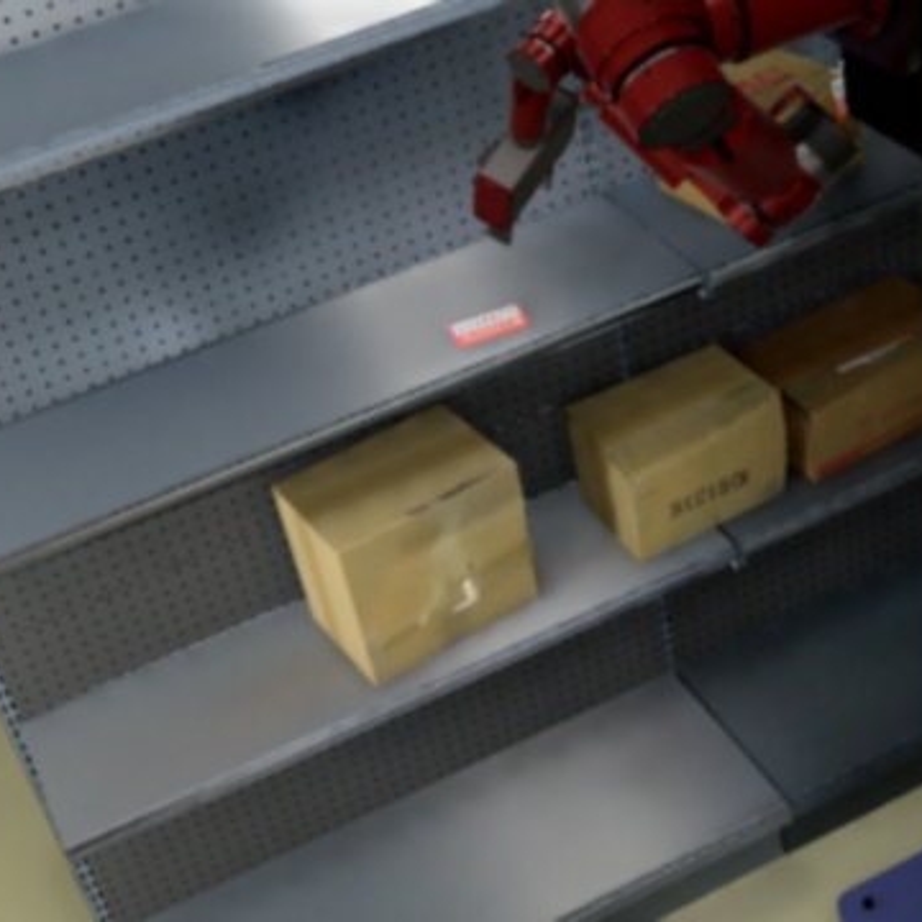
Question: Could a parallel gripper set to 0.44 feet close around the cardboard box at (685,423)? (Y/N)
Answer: N

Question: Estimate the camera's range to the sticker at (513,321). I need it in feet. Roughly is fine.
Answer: 7

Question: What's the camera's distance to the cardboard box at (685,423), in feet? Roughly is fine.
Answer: 8

